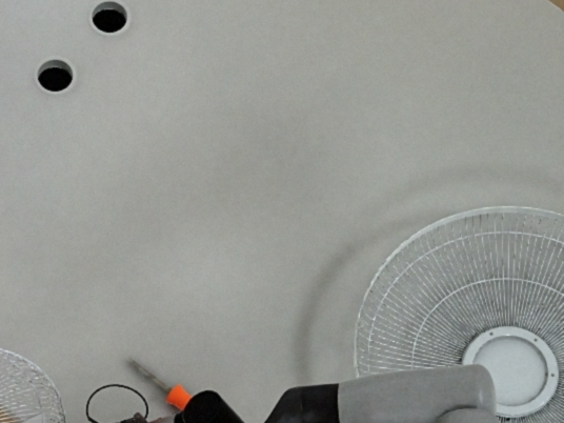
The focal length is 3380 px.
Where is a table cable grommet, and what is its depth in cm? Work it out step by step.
Pixel: (98, 20)
Endpoints: (87, 17), (131, 17)
Apparent size = 131 - 87 = 44 px
True size ~ 6.4 cm
Depth = focal length * true size / apparent size = 3380 * 6.4 / 44 = 491.6 cm
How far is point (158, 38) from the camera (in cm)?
493.2
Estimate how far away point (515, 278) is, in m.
4.787
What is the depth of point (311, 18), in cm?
494.4
